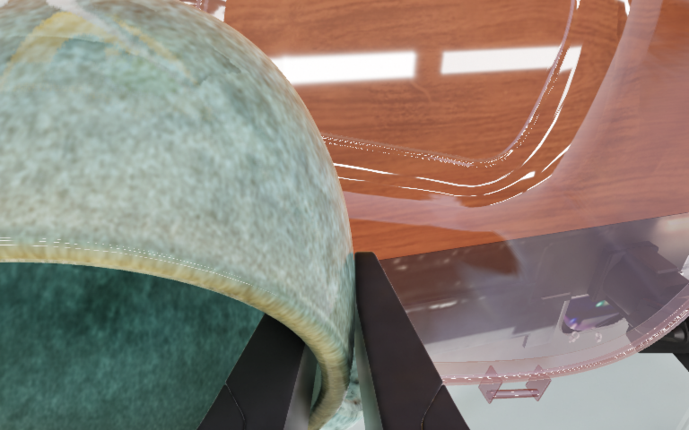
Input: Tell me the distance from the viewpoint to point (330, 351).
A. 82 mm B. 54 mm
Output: A
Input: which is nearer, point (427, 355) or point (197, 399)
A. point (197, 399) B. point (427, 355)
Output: B
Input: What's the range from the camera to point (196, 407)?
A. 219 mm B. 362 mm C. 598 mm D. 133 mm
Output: D
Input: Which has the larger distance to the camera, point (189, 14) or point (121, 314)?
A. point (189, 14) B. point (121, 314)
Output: B
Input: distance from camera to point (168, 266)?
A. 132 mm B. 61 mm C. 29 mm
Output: B
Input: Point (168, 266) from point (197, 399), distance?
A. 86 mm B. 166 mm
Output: A
